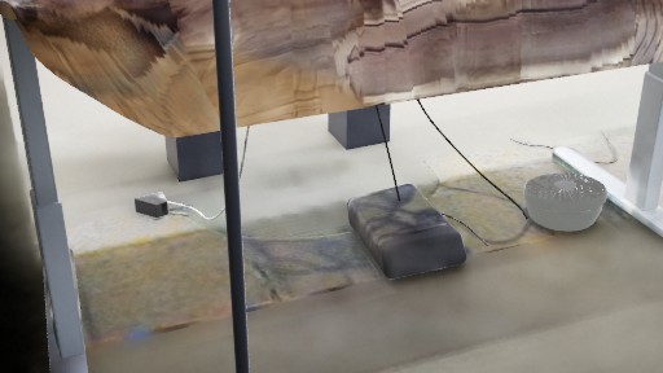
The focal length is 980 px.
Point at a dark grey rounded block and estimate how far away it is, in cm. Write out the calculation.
Pixel: (411, 226)
Opposite edges: (361, 241), (447, 220)
Apparent size = sqrt((447 - 361)^2 + (241 - 220)^2) = 89 px
True size: about 21.5 cm
Distance from the camera = focal length * true size / apparent size = 980 * 21.5 / 89 = 236.7 cm
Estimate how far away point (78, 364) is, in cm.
196.2
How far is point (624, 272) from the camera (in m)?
2.299
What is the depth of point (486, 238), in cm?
243.1
